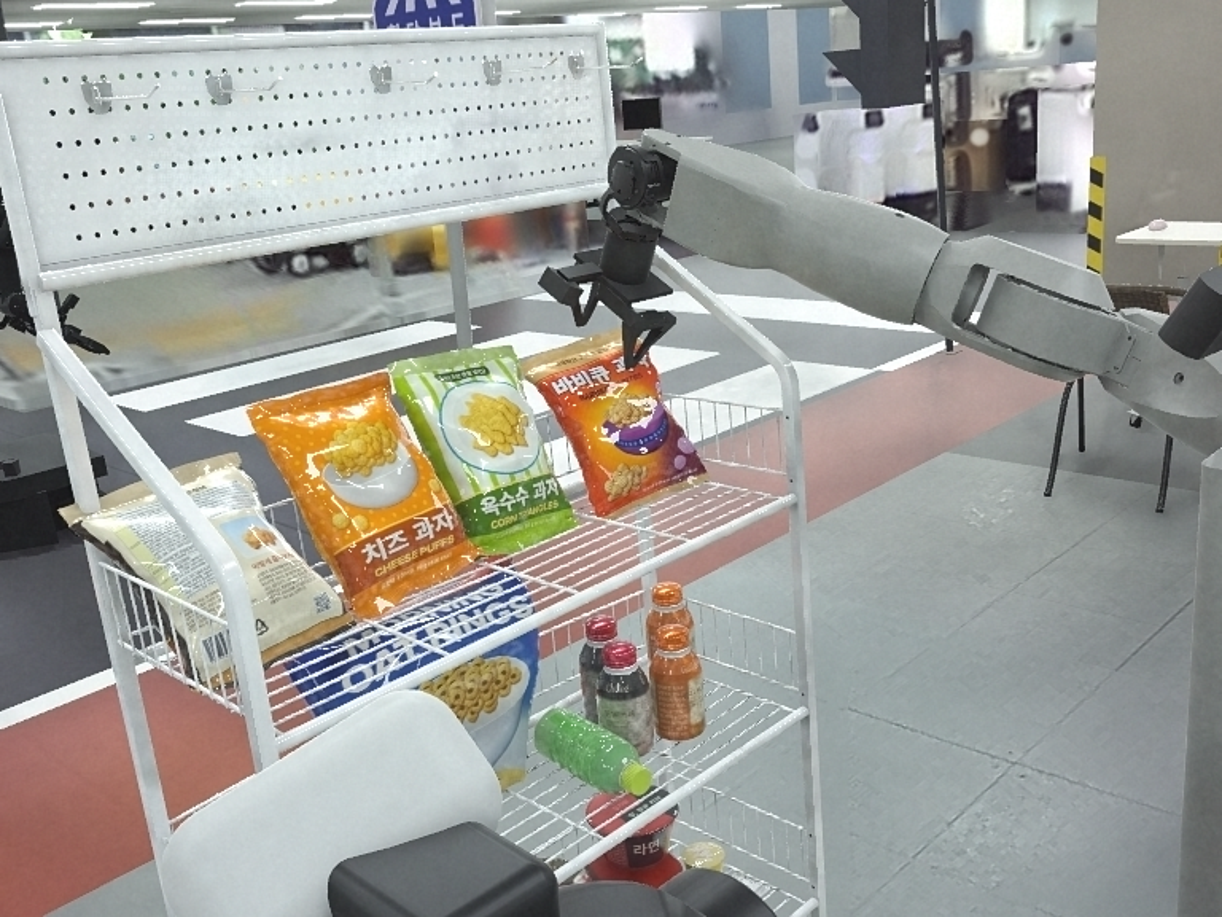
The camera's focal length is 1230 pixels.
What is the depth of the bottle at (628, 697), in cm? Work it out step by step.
Physical size ≈ 6.0 cm
Edge pixels: (597, 701), (650, 696)
Size in pixels = √((650 - 597)² + (701 - 696)²) = 53 px
Depth = focal length × physical size / size in pixels = 1230 × 6.0 / 53 = 139.2 cm
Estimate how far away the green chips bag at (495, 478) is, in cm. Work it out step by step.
Physical size ≈ 22.9 cm
Edge pixels: (448, 351), (521, 548)
Size in pixels = √((521 - 448)² + (548 - 351)²) = 210 px
Depth = focal length × physical size / size in pixels = 1230 × 22.9 / 210 = 134.1 cm
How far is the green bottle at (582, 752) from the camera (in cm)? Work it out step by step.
Physical size ≈ 5.8 cm
Edge pixels: (571, 773), (598, 726)
Size in pixels = √((598 - 571)² + (773 - 726)²) = 54 px
Depth = focal length × physical size / size in pixels = 1230 × 5.8 / 54 = 132.1 cm
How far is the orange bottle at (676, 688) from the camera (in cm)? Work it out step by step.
Physical size ≈ 13.7 cm
Edge pixels: (672, 624), (680, 741)
Size in pixels = √((680 - 672)² + (741 - 624)²) = 117 px
Depth = focal length × physical size / size in pixels = 1230 × 13.7 / 117 = 144.0 cm
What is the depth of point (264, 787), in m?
0.565
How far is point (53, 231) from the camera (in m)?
1.020
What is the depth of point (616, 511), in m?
1.394
